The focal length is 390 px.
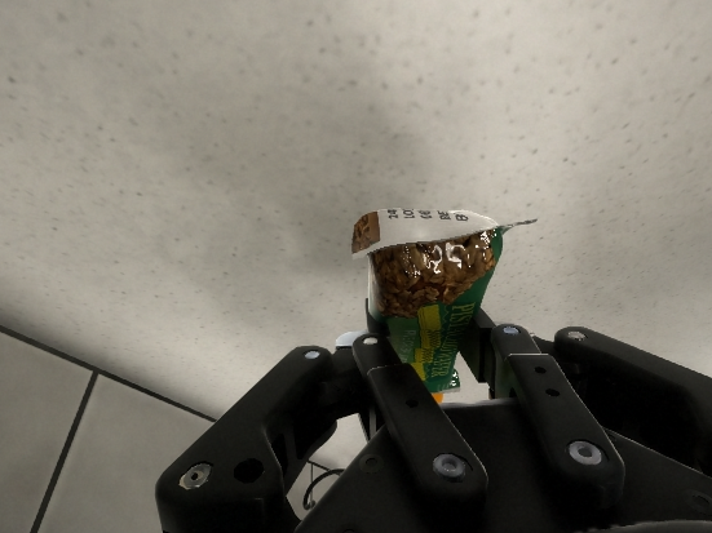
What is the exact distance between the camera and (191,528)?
0.237 ft

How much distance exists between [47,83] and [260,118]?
84 millimetres

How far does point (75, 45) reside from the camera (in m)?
0.15

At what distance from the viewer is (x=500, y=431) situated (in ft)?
0.28

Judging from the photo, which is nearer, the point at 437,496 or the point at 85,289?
the point at 437,496

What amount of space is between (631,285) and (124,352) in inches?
16.42

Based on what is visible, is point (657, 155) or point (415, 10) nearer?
point (415, 10)

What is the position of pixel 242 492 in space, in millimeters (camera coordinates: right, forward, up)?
(-20, 72, -40)

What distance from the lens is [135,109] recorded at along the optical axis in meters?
0.17

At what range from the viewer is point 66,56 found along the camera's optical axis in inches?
6.02

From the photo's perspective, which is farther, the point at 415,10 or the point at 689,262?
the point at 689,262

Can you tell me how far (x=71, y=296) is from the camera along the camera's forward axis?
10.58 inches

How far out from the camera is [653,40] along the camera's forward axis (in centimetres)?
16.0

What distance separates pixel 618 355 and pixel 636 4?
141 millimetres

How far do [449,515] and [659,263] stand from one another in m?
0.31

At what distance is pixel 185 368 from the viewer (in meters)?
0.36

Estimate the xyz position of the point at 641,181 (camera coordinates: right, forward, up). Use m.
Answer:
(0.167, 0.221, 0.050)
